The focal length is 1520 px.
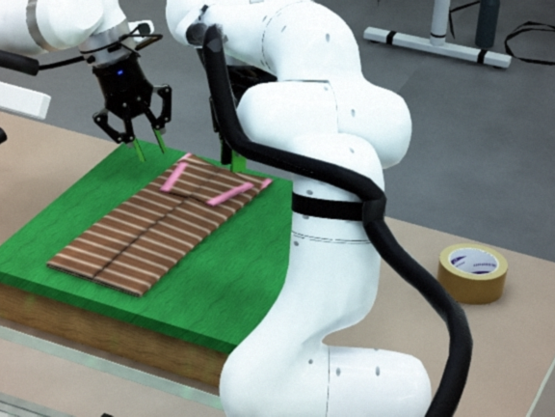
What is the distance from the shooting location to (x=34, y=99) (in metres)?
1.707

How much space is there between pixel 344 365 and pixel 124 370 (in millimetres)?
519

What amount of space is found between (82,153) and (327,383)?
1.104 meters

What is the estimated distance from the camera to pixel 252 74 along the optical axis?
2293 millimetres

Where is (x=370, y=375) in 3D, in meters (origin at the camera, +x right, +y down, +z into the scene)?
(0.111, 0.200, 1.816)

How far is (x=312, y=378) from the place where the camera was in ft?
5.933

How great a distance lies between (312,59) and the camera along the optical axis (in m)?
1.883

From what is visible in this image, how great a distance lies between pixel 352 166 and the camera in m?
1.783

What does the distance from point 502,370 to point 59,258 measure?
2.251 feet

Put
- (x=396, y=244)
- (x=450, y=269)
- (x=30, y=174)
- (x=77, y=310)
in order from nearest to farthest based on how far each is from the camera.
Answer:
1. (x=396, y=244)
2. (x=77, y=310)
3. (x=450, y=269)
4. (x=30, y=174)

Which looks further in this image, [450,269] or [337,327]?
[450,269]

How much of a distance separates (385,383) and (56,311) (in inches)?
25.39

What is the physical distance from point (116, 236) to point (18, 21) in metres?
0.359

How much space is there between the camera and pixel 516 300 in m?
2.454

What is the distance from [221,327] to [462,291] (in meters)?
0.462

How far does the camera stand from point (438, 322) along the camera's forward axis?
2384mm

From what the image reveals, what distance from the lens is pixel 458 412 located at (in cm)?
218.9

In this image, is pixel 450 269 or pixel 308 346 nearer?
pixel 308 346

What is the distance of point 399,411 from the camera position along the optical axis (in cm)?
181.5

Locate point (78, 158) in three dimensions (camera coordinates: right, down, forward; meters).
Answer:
(-0.362, -0.090, 2.767)

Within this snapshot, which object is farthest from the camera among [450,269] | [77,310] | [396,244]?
[450,269]

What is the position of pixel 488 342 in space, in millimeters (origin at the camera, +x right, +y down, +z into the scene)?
(325, 206, 2347)

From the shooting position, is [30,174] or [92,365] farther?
[30,174]
